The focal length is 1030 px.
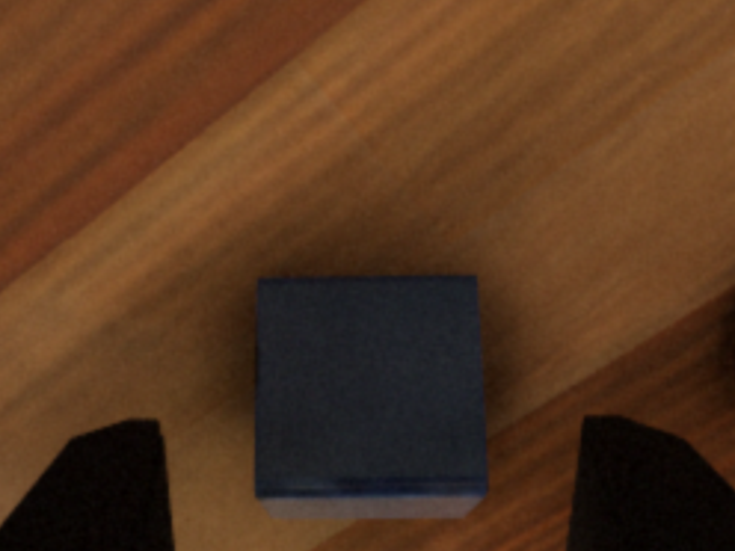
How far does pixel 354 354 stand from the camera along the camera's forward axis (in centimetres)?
13.2

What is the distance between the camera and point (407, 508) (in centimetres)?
13.9

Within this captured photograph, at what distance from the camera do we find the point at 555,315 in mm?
139

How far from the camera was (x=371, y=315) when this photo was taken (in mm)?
133

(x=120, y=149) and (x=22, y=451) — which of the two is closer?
(x=120, y=149)

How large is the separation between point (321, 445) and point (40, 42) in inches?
2.33

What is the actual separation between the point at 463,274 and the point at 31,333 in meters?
0.059

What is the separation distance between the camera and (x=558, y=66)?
4.87 inches

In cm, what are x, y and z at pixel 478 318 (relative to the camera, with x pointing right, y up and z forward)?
(1.4, -0.6, 13.3)

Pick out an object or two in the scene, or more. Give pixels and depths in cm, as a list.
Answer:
- blue block (327, 348): 13.2 cm

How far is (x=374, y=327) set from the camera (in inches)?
5.22

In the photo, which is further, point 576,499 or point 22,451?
point 22,451

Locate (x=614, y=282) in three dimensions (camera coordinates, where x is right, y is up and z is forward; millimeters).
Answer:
(33, -1, 137)

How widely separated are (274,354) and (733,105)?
0.064 m

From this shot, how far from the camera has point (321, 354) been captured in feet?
0.431

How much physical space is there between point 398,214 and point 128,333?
4.0 cm

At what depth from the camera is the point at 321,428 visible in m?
0.129
